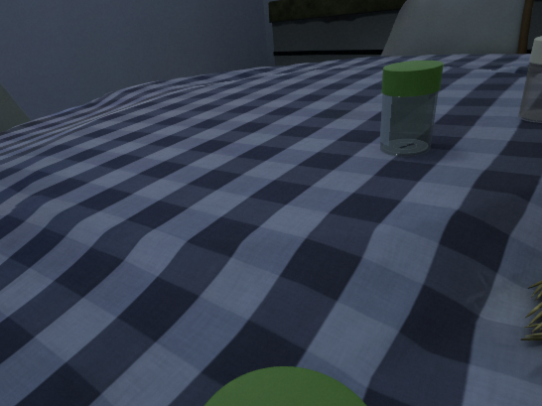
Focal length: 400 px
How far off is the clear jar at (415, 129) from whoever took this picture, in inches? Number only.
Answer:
14.5
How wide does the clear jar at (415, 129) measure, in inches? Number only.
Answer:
1.8
